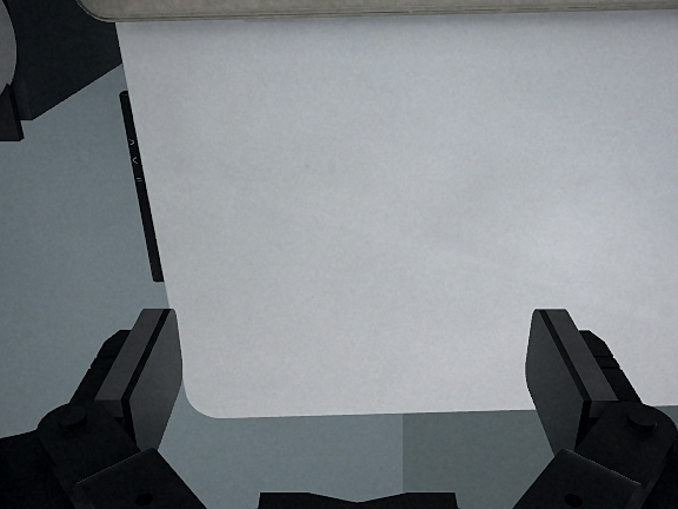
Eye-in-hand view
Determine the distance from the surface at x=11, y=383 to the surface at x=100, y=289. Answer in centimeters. 34.2 centimeters
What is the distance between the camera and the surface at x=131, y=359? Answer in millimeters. 139 millimeters
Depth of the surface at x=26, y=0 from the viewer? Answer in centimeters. 55.7 centimeters
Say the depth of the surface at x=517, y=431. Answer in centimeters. 158.0 centimeters
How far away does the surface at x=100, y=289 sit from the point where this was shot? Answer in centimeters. 142.2 centimeters
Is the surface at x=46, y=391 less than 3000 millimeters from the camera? yep
